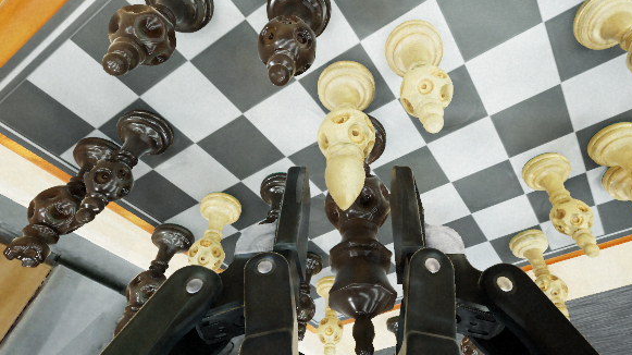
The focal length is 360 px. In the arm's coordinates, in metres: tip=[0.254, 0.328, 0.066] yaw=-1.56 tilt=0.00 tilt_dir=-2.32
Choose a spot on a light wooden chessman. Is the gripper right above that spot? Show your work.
Light wooden chessman: at (615, 24)
Going straight down, the gripper lands at: (349, 156)
Gap right in the image: about 0.116 m
Gap up in the image: about 0.040 m
Image right, in the arm's axes = (cos(yaw), sin(yaw)) = (cos(-1.56), sin(-1.56)) = (0.011, -1.000)
Image up, in the arm's axes = (-sin(yaw), cos(yaw)) = (1.000, 0.011)
Move = gap right * image right + gap up * image up = 0.116 * (0.011, -1.000) + 0.040 * (1.000, 0.011) = (0.041, -0.116) m
Goal = tip + move = (0.254, 0.328) + (0.041, -0.116) = (0.295, 0.212) m
Distance to move = sqrt(0.041^2 + (-0.116)^2) = 0.123 m
Lined up (within 0.02 m)? 0.123 >= 0.02, so no
